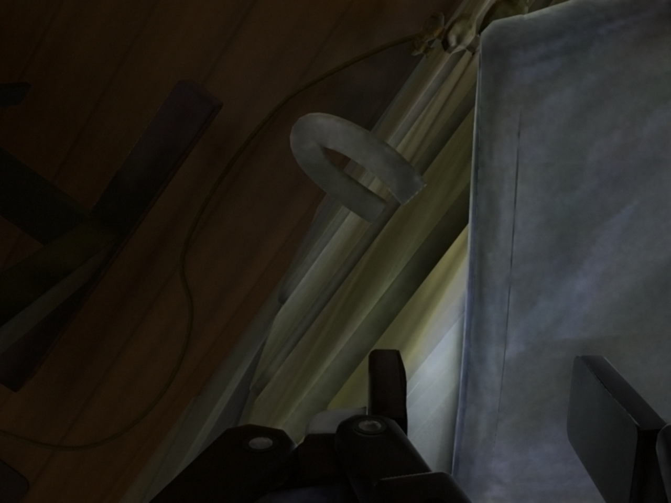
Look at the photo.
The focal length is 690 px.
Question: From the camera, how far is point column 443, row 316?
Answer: about 21.2 cm

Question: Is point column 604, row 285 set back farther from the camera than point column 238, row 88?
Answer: no

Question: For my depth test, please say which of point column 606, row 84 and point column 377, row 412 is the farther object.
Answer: point column 606, row 84

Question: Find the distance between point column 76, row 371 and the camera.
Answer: about 124.8 cm

